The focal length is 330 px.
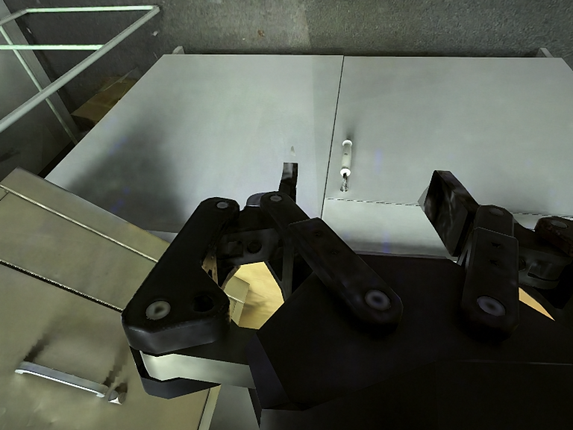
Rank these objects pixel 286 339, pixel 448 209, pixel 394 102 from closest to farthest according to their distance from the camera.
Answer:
pixel 286 339, pixel 448 209, pixel 394 102

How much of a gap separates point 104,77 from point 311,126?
1056 mm

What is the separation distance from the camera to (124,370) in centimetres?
41.3

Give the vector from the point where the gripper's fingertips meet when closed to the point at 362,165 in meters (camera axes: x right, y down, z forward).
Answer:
(0.117, -0.082, 0.506)

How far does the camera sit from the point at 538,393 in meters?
0.04

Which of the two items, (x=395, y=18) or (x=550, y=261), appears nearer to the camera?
(x=550, y=261)

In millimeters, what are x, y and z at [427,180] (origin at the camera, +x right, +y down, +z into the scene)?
(271, -66, 633)

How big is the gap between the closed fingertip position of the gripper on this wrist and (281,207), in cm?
7.0

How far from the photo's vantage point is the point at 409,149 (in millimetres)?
698

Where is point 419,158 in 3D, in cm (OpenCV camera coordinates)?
(27.3, -11.5, 67.7)

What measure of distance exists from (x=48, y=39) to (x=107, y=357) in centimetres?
140.5

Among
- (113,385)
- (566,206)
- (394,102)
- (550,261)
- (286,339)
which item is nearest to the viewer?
(286,339)

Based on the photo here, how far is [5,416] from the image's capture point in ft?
1.10

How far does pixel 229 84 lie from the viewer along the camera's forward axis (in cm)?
94.4

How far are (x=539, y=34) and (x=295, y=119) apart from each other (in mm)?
815

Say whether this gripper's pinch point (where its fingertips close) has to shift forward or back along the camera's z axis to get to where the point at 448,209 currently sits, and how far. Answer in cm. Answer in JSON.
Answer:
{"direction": "back", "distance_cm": 3.0}

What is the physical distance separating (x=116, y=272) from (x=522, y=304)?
485 mm

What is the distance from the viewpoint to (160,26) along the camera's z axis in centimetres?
116.6

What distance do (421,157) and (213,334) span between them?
27.04 inches

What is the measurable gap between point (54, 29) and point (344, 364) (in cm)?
164.3

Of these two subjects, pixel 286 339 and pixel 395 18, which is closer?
pixel 286 339

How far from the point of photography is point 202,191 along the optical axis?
654 millimetres

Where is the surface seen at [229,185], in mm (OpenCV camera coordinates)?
(-114, -59, 660)

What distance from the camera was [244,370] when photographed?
74 millimetres

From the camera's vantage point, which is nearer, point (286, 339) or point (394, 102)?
point (286, 339)

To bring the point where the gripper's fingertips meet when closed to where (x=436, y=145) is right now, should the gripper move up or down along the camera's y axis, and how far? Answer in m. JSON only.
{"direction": "up", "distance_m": 0.127}

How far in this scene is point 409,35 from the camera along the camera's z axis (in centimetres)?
104.9
